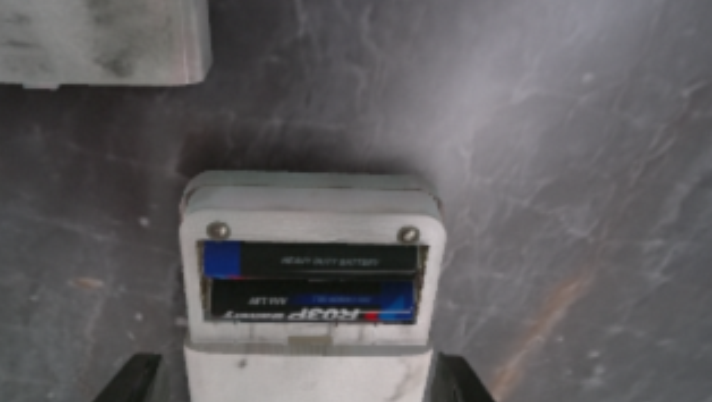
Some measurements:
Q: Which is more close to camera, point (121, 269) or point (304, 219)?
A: point (304, 219)
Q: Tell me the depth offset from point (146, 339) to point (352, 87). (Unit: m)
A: -0.038
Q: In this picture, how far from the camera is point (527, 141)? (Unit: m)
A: 0.111
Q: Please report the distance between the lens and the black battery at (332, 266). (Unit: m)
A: 0.107
